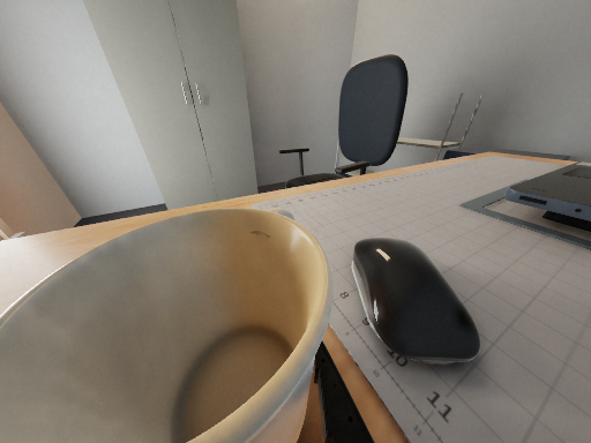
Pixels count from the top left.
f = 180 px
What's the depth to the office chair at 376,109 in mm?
1109
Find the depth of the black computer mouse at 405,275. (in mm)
128
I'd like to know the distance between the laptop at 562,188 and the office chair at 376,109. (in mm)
1083
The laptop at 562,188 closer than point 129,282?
No.
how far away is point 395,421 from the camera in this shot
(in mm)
91
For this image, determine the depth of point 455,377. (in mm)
105
